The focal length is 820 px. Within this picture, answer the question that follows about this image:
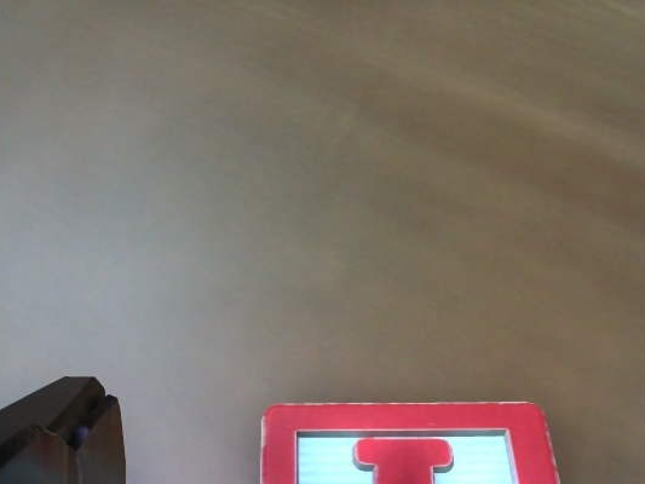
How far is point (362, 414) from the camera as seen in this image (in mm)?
85

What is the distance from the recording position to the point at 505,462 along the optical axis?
0.274 feet

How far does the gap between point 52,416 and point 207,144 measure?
0.099m

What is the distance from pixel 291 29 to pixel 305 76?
0.017 meters

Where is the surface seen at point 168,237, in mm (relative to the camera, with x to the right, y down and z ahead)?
(-26, -1, 140)

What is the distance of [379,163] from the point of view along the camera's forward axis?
15.2 centimetres

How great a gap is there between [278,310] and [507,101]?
0.223 feet

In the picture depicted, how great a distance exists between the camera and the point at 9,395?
0.392ft

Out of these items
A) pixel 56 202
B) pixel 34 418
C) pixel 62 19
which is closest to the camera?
pixel 34 418

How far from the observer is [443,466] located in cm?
8.2

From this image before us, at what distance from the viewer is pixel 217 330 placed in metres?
0.128

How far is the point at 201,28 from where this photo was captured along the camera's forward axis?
179 millimetres

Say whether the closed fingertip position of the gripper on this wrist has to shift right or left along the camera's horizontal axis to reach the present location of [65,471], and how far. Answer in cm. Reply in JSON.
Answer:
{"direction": "left", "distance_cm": 2.8}

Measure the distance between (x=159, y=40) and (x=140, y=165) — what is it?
0.125 ft

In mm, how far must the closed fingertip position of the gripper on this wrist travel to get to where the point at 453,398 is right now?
43

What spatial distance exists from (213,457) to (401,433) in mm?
39

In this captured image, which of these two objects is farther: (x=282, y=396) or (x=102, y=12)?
(x=102, y=12)

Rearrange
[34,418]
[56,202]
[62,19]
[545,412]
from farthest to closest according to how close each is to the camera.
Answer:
1. [62,19]
2. [56,202]
3. [545,412]
4. [34,418]

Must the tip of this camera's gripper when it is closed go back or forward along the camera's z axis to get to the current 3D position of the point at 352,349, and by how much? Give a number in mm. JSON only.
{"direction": "forward", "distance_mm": 47}

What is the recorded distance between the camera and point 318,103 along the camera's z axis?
163mm

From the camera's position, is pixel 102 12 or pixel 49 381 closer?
pixel 49 381

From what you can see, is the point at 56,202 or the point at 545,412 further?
the point at 56,202

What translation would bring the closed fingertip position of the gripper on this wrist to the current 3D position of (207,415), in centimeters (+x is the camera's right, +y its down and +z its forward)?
(-2.6, 0.8, 3.9)

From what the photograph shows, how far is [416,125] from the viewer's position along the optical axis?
0.523ft

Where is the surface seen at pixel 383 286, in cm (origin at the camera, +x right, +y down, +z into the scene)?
(1.0, 0.7, 13.4)

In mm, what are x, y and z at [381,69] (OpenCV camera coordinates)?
(12, -36, 170)
